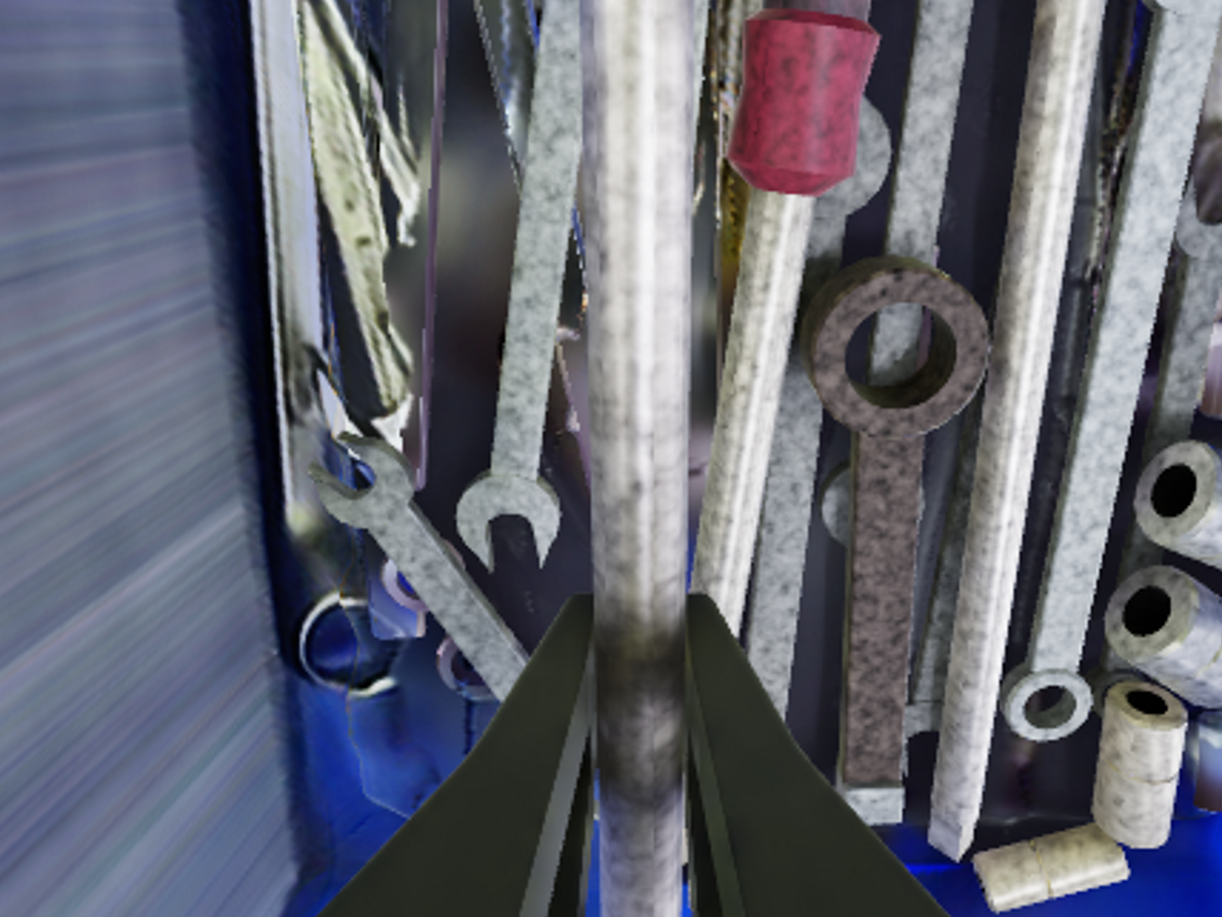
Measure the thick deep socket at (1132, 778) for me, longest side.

0.041 metres

